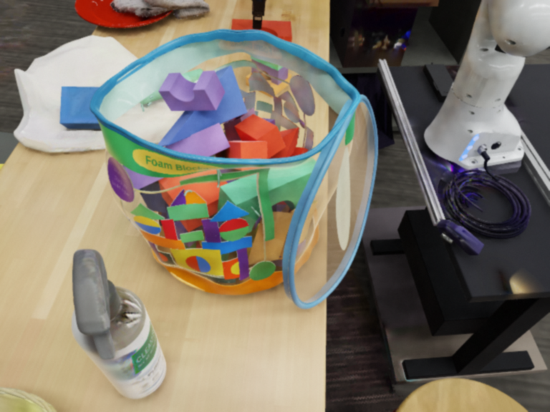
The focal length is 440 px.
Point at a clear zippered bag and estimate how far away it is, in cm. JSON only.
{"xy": [198, 207], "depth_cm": 53.5}
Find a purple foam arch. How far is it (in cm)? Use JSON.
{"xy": [201, 93], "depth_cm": 56.8}
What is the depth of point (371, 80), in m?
2.13
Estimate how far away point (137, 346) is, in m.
0.44
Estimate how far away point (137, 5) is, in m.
1.12
